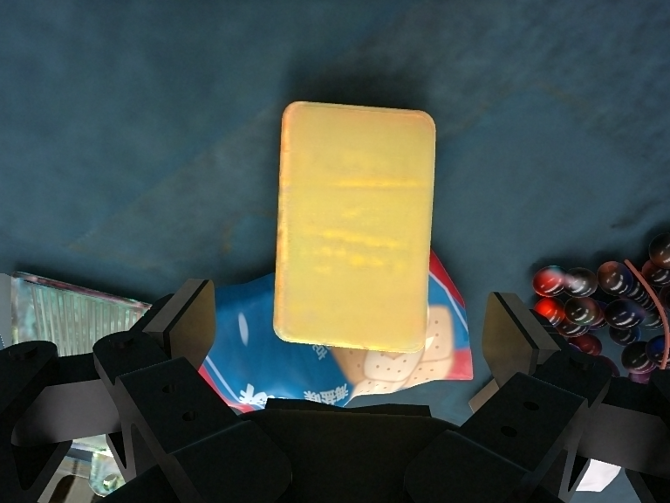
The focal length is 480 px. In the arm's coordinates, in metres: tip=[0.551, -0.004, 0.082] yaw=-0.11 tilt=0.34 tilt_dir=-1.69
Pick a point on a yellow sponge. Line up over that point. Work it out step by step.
Yellow sponge: pixel (343, 273)
Spot straight below the gripper: (353, 194)
Offset right in the image ≈ -0.003 m
Offset up in the image ≈ -0.030 m
Image right, in the arm's axes = (cos(yaw), sin(yaw)) = (cos(-0.11), sin(-0.11)) = (0.994, -0.110)
Image up, in the arm's axes = (-sin(yaw), cos(yaw)) = (0.110, 0.994)
Move = offset right * image right + offset up * image up = -0.003 * (0.994, -0.110) + (-0.030) * (0.110, 0.994) = (-0.006, -0.029) m
Goal = tip + move = (0.551, -0.004) + (-0.006, -0.029) = (0.545, -0.033) m
Length of the move = sqrt((-0.006)^2 + (-0.029)^2) = 0.030 m
Already lined up (within 0.02 m)? 0.030 >= 0.02, so no
